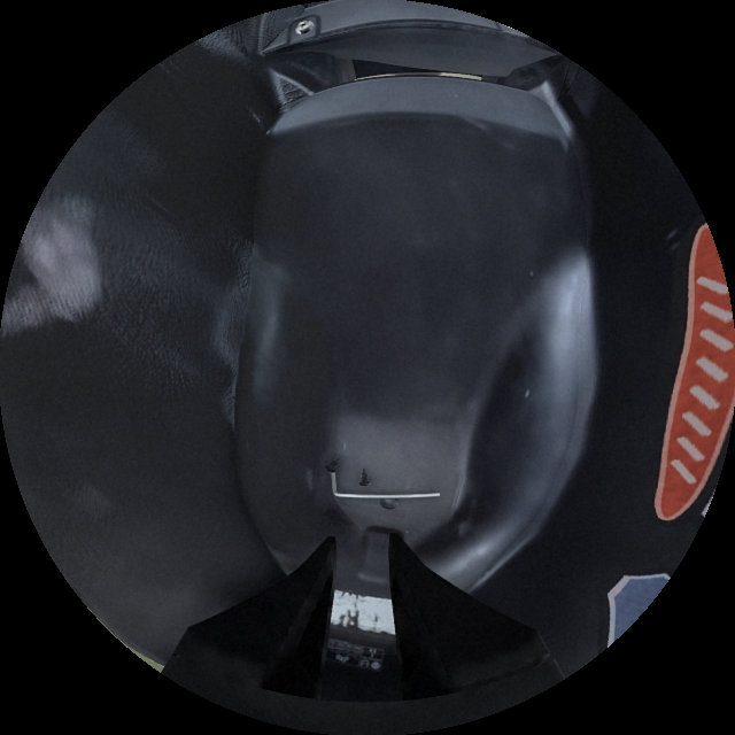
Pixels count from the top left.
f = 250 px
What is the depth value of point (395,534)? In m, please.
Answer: 0.085 m
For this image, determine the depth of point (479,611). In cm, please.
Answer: 3.2 cm
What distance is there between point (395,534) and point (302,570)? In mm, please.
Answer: 41 mm
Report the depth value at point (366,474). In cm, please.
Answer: 24.4 cm
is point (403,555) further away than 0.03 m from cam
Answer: yes
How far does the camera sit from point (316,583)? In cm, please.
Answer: 5.3 cm
